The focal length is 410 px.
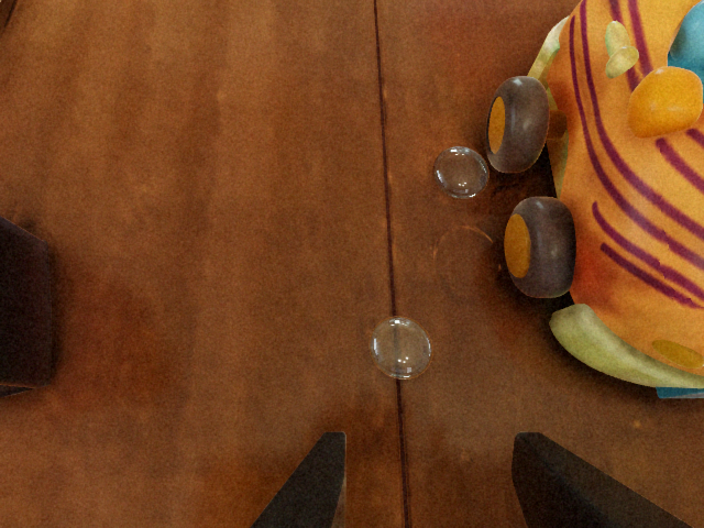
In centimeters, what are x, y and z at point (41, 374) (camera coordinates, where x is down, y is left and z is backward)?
(3.1, 8.8, -11.7)

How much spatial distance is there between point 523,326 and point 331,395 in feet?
0.204

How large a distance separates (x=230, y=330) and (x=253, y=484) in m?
0.043

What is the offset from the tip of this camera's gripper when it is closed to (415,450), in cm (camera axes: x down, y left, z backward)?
(1.6, -0.3, -3.7)

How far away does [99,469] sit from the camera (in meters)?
0.113

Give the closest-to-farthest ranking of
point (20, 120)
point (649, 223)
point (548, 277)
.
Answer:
point (649, 223) → point (548, 277) → point (20, 120)

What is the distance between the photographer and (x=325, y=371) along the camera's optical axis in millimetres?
122

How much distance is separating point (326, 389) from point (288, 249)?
0.152 feet

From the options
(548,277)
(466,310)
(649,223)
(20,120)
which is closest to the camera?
(649,223)

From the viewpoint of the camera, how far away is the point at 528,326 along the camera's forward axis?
0.127m

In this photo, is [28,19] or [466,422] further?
[28,19]

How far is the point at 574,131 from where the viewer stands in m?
0.122

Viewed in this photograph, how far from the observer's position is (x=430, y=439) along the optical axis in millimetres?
116

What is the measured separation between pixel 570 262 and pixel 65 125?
0.175 meters

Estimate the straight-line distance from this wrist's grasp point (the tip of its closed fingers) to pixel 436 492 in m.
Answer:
0.043

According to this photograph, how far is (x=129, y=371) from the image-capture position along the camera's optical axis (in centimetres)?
12.2

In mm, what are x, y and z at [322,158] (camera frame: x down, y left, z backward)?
(-38, 10, -147)

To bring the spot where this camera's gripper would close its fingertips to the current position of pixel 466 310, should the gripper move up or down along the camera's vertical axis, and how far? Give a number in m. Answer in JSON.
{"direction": "up", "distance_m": 0.022}

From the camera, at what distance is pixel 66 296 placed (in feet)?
0.426

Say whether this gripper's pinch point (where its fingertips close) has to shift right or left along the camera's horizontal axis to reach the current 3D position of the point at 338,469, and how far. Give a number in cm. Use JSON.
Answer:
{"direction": "left", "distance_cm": 1.7}

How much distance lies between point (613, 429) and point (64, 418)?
0.156 m

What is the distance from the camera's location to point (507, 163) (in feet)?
0.422

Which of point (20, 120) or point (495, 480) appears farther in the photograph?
point (20, 120)

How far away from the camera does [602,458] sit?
11.4cm

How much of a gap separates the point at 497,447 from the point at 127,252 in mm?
129

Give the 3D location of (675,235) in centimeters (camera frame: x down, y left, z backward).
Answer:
(-0.6, -6.4, -8.1)

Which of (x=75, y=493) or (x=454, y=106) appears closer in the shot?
(x=75, y=493)
